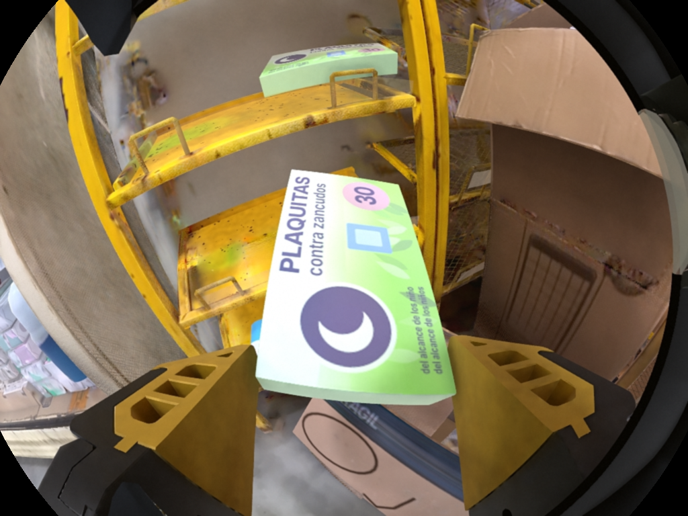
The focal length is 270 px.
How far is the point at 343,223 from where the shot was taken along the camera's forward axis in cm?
13.1

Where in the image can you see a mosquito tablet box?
[334,230]

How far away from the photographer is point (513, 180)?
0.261 m

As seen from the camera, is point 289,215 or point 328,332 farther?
point 289,215

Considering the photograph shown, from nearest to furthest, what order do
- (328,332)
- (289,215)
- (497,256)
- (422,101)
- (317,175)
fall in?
(328,332), (289,215), (317,175), (422,101), (497,256)

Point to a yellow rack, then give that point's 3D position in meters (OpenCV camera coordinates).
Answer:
(206,271), at (-0.176, 0.018, 0.308)

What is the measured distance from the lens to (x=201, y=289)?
23.3 centimetres

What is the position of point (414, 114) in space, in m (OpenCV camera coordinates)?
(0.077, -0.156, 0.252)

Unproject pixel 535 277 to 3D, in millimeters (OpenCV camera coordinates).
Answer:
(247, 25, 281)

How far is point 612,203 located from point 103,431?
34.4 cm

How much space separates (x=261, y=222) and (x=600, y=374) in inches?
20.11

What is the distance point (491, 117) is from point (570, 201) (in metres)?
0.125

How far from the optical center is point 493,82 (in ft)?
0.622

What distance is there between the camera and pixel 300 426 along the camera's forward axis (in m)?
0.240

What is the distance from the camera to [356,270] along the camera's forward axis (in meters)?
0.112

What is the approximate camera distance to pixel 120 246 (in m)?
0.184

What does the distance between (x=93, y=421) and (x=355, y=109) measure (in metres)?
0.257

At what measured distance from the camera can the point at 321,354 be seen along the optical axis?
8.7cm
